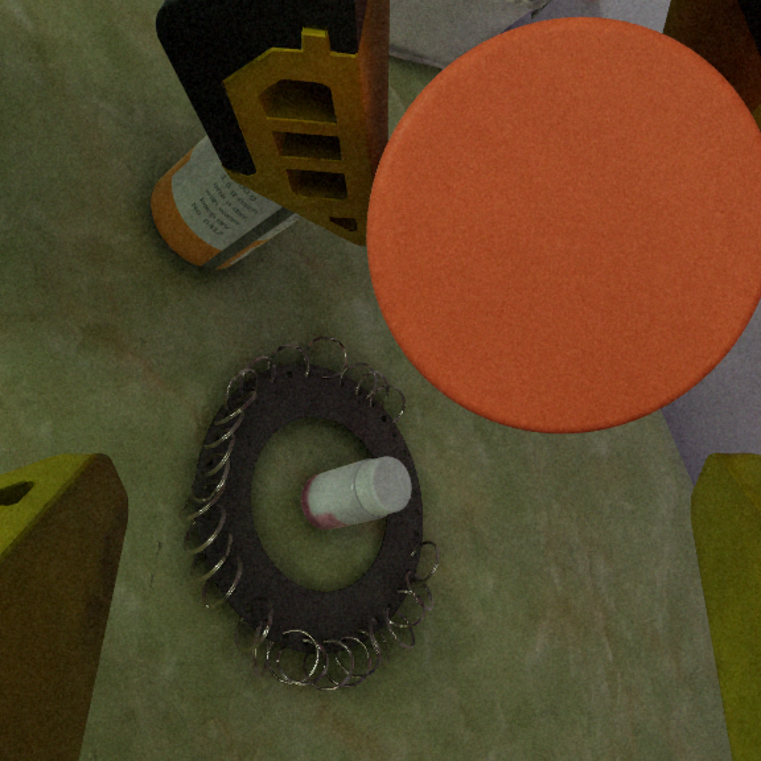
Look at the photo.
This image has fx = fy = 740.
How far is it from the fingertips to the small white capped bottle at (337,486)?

approx 24.1 centimetres

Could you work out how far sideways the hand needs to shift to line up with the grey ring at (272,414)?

7.3 centimetres left or so.

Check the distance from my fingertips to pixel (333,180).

6.1 centimetres away.

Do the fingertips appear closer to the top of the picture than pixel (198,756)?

Yes.

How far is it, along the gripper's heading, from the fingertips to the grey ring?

The grey ring: 17.4 centimetres.

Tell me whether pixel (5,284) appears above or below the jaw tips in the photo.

In the photo, pixel (5,284) is above the jaw tips.

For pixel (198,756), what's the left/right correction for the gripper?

Roughly 8.8 centimetres left.

